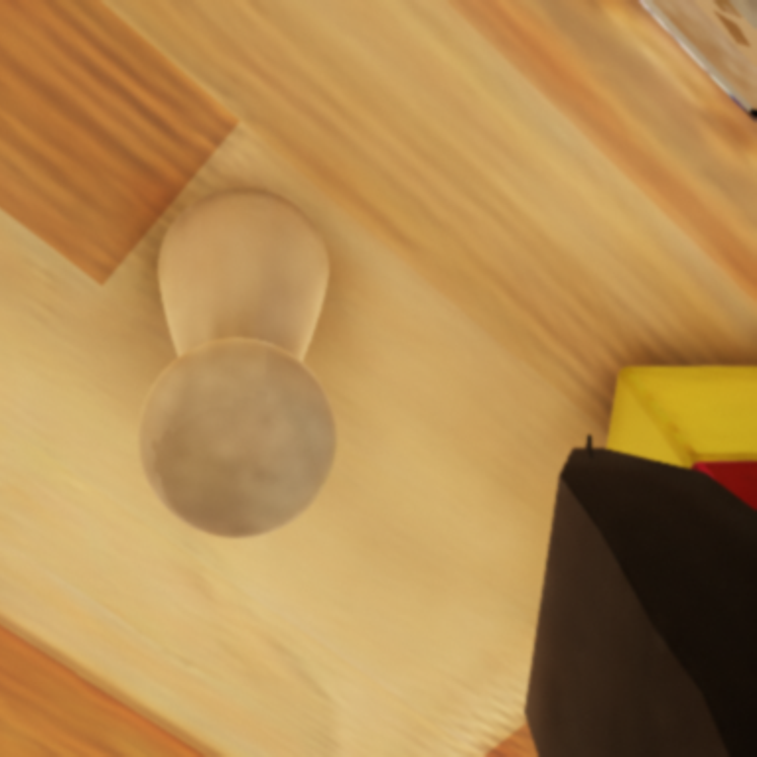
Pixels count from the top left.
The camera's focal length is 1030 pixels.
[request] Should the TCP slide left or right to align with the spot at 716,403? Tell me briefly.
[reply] Right for the spot at 716,403.
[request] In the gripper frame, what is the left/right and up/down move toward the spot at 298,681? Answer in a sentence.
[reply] You'd go 11 mm right and 78 mm down.
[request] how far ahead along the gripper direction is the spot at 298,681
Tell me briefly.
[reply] 74 mm more.
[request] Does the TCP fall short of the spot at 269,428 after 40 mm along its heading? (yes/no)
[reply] No
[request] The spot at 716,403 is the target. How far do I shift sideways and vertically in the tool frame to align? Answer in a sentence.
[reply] You'd move 68 mm right and 15 mm down.
